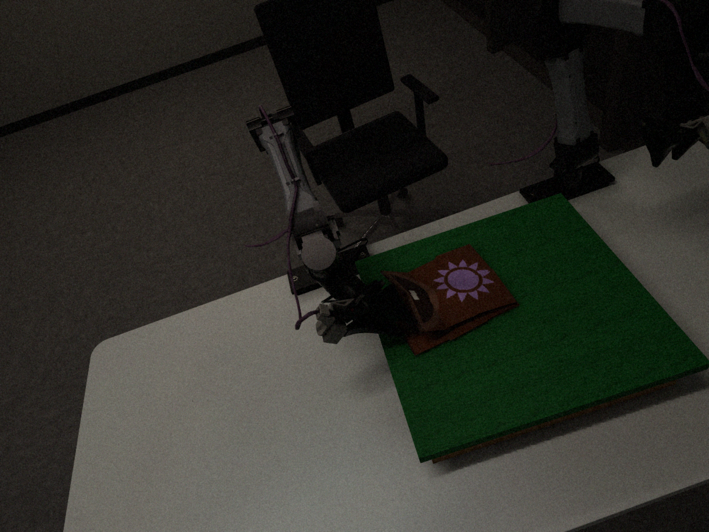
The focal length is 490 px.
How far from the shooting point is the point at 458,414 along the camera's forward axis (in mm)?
797

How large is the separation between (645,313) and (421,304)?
1.261 ft

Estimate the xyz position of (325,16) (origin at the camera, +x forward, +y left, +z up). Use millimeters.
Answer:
(1786, 107, 916)

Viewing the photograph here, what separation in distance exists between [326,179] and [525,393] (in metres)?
1.294

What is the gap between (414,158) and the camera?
73.02 inches

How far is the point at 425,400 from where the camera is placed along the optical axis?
32.53 inches

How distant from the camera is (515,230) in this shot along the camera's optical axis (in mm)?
1034

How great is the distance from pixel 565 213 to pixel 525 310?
0.271 metres

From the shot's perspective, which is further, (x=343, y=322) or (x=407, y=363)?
(x=407, y=363)

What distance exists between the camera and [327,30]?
1814 millimetres

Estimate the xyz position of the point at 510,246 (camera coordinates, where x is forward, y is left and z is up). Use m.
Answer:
(1.007, -0.324, 0.040)

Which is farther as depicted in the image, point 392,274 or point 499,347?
point 392,274

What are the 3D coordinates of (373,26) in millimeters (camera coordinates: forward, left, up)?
(1865, -73, 920)

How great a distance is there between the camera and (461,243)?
104.4 centimetres

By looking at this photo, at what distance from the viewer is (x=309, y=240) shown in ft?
2.598

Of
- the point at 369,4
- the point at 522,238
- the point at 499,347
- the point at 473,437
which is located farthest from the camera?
the point at 369,4

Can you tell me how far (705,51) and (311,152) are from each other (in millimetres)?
1223

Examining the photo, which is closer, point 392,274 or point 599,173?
point 392,274

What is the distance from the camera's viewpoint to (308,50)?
1.829 metres

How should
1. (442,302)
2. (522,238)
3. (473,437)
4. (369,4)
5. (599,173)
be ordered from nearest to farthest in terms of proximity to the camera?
(473,437), (442,302), (522,238), (599,173), (369,4)

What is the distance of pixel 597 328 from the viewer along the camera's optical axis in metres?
0.842

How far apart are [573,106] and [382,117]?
1.165 m

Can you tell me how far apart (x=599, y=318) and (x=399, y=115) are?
1447 mm
